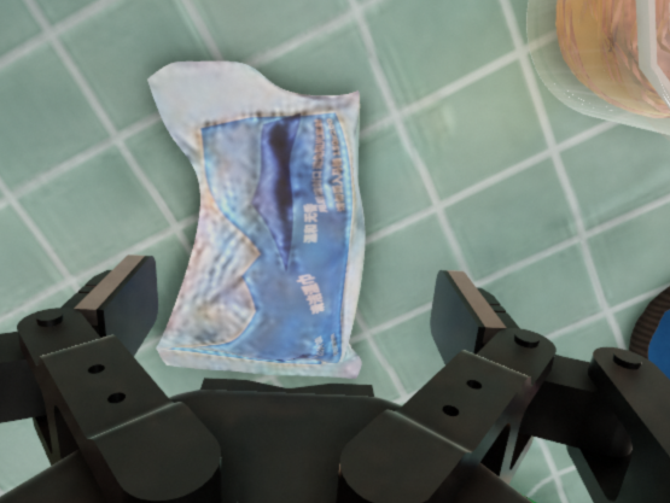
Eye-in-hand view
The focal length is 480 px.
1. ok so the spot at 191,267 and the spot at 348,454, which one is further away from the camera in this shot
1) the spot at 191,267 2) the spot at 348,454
1)
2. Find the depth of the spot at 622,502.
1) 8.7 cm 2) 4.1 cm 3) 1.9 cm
1)
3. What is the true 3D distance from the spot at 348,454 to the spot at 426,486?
1.0 cm
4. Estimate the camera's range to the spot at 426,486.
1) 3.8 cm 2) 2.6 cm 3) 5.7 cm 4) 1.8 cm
3)
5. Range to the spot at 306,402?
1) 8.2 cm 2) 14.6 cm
1)
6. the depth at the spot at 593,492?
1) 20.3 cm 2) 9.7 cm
2)
